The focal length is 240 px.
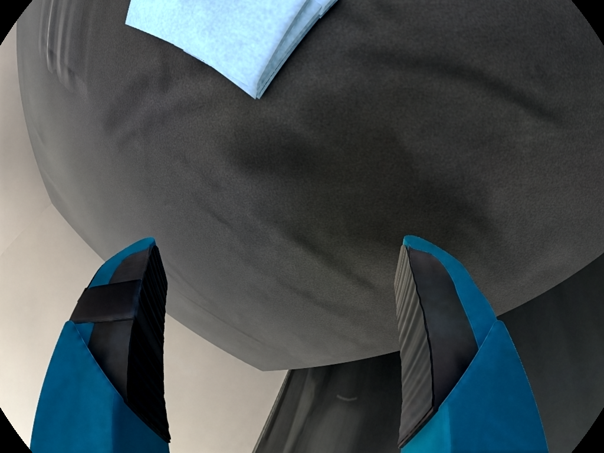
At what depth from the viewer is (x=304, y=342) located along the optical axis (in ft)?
1.330

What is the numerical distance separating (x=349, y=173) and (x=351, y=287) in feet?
0.443

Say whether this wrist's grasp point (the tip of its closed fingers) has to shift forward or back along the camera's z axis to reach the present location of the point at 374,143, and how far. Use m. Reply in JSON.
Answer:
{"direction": "forward", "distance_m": 0.041}

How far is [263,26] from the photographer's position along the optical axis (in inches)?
4.10

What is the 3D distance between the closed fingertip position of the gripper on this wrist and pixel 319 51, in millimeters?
121

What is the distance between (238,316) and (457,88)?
1.502 ft

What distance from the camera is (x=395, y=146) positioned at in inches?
5.74

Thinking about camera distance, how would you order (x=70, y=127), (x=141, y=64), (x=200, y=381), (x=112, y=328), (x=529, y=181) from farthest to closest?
1. (x=200, y=381)
2. (x=70, y=127)
3. (x=141, y=64)
4. (x=529, y=181)
5. (x=112, y=328)

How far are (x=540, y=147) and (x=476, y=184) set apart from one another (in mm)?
59

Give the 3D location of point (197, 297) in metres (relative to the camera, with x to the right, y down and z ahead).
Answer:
(-0.212, 0.144, 0.445)

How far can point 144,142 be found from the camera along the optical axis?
0.717 ft

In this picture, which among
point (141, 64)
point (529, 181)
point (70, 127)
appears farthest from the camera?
point (70, 127)

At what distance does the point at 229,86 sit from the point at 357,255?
181 mm

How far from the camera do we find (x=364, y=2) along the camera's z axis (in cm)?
9.2

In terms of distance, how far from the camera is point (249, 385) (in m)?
0.671

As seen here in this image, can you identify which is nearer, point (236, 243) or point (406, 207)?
point (406, 207)

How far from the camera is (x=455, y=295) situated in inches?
2.38

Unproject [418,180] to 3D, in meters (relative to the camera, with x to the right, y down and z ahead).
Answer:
(0.082, -0.032, 0.155)

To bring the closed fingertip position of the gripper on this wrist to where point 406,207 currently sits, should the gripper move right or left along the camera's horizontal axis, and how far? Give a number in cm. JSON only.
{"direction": "right", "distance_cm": 8.8}

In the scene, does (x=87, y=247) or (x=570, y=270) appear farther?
(x=87, y=247)

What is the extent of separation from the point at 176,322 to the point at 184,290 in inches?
13.50

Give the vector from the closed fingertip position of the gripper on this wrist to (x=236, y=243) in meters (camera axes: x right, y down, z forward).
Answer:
(-0.067, 0.007, 0.164)

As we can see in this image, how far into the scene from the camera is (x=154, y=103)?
0.596 ft

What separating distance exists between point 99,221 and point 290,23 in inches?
22.82

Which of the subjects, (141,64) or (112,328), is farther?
(141,64)

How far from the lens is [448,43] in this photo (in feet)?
0.299

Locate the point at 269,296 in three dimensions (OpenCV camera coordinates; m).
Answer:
(-0.046, 0.098, 0.328)
